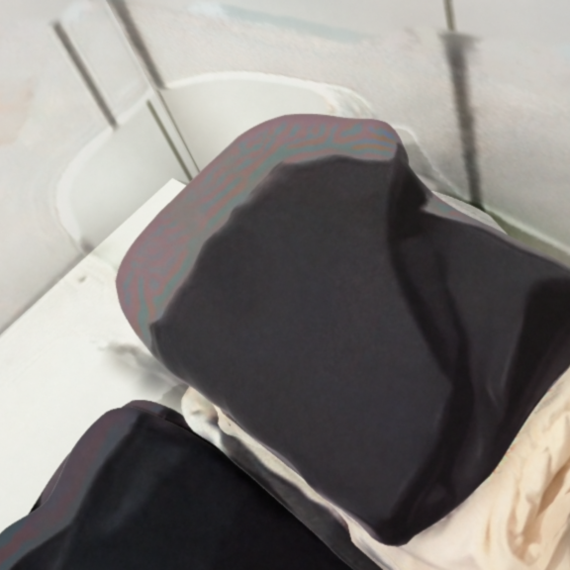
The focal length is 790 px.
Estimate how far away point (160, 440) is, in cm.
45.1
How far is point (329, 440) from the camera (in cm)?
32.3
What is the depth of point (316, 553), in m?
0.401
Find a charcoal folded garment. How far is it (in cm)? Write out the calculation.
Pixel: (429, 331)
Endpoints: (249, 435), (440, 199)
Size in the image = √((440 - 249)² + (435 - 199)²) = 304 px
Real size ≈ 13.8 cm
Depth = focal length · real size / size in the image = 790 · 13.8 / 304 = 35.9 cm
